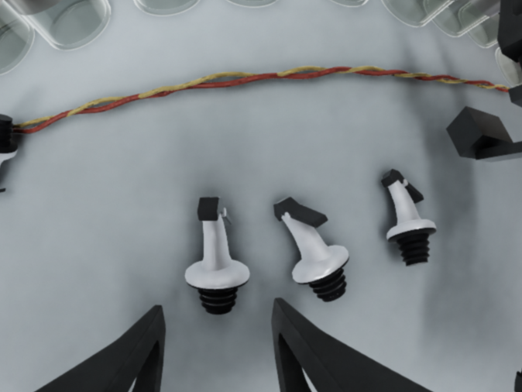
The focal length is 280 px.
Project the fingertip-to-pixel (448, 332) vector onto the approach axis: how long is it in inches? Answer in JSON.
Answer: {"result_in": 1}
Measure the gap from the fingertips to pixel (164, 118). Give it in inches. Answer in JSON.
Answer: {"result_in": 5}
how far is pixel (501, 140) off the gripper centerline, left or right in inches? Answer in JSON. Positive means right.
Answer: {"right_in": 7}
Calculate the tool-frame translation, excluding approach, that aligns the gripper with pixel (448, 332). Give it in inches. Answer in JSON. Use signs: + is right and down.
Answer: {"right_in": 8, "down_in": 3}
